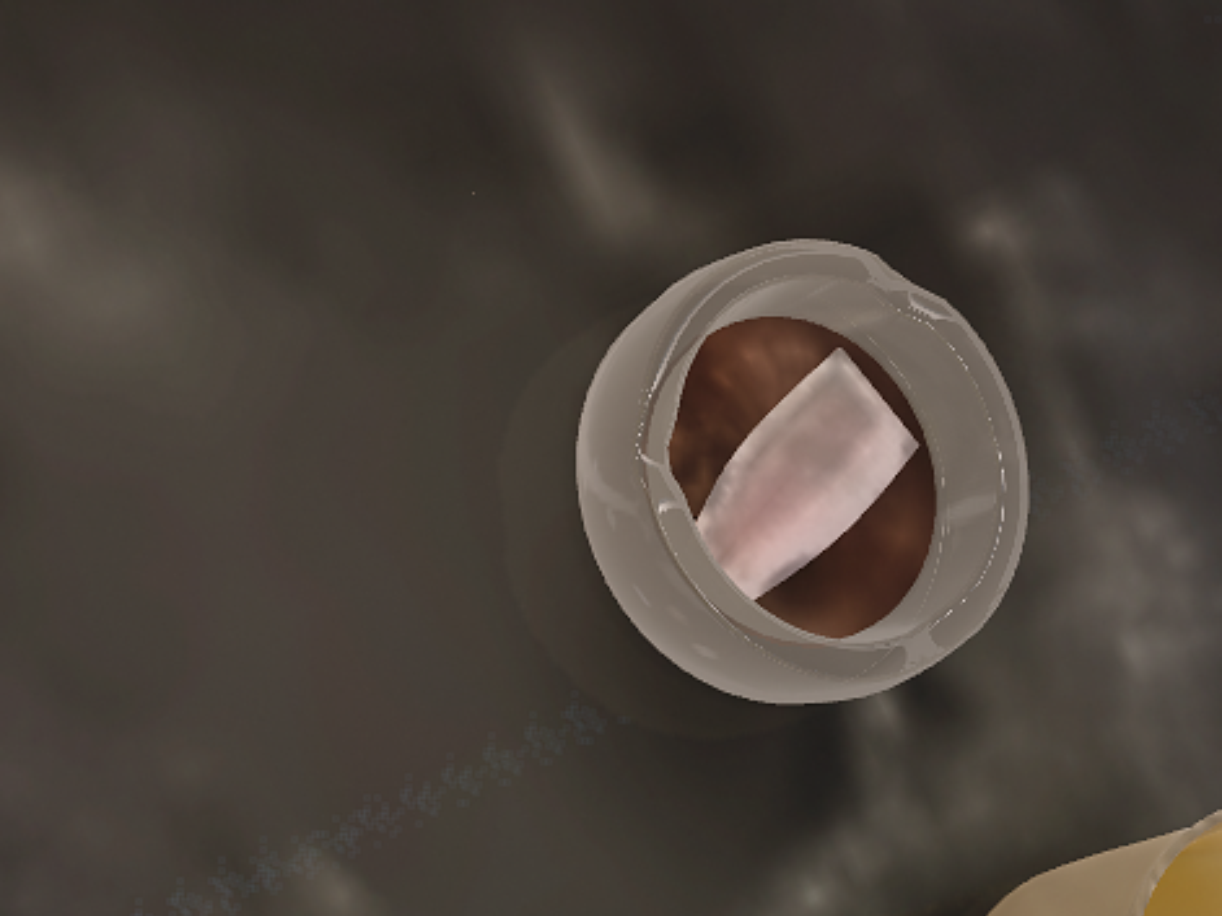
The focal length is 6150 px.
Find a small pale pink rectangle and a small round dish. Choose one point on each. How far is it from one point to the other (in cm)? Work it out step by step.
Small pale pink rectangle: pixel (774, 476), depth ~ 141.8 cm
Small round dish: pixel (649, 504), depth ~ 138.2 cm
Gap across the image ~ 3.1 cm
Depth gap = 141.8 - 138.2 = 3.6 cm
Distance = sqrt(gap across the image**2 + depth gap**2) = sqrt(3.1**2 + 3.6**2) = 4.8 cm
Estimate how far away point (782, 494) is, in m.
1.418
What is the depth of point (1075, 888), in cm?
140.1
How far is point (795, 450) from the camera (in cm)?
142.2
